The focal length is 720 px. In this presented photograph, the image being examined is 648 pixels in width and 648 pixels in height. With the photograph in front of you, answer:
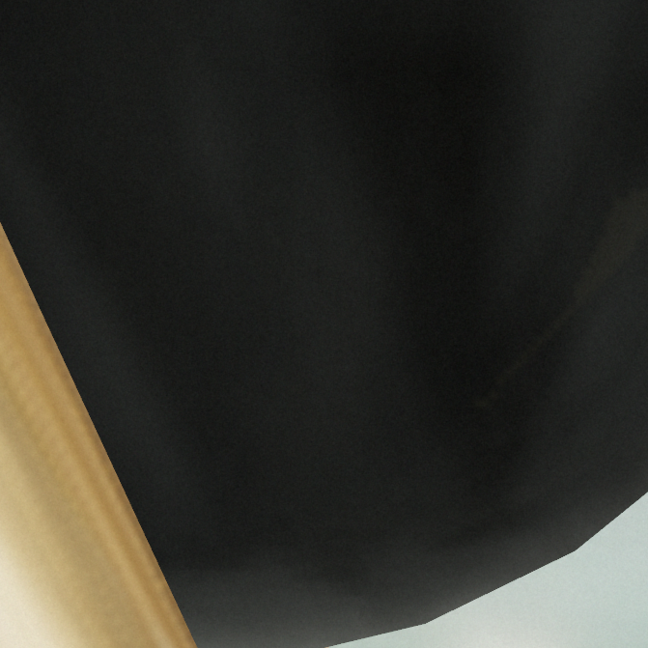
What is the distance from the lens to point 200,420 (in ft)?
0.329

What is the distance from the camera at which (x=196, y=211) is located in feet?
0.283

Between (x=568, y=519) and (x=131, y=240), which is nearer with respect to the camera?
(x=131, y=240)

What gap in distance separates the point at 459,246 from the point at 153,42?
42 millimetres

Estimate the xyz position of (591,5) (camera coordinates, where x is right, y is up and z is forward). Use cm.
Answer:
(2.8, 3.4, 7.5)

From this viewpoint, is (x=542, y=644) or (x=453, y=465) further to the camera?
(x=542, y=644)

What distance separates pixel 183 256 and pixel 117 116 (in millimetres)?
18

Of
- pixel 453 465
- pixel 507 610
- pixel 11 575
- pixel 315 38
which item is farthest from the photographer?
pixel 507 610

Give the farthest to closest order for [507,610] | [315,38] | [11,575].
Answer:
[507,610]
[315,38]
[11,575]

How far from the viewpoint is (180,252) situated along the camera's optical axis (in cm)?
8.9

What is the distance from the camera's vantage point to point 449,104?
80mm

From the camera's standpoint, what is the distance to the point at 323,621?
127mm

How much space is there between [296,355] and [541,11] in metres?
0.050

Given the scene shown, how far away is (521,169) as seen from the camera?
8.3 centimetres

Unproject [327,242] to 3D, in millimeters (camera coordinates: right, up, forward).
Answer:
(1, 10, 88)

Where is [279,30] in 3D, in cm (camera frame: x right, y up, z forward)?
(-0.5, 3.1, 7.7)

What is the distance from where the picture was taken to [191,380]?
0.097 meters

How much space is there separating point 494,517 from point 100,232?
0.074 metres

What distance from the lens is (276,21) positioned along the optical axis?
7.6 centimetres

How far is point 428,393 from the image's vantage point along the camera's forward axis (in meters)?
0.098

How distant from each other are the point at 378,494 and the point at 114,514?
77 millimetres

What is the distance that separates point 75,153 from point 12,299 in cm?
5.7

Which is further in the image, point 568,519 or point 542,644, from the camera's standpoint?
point 542,644
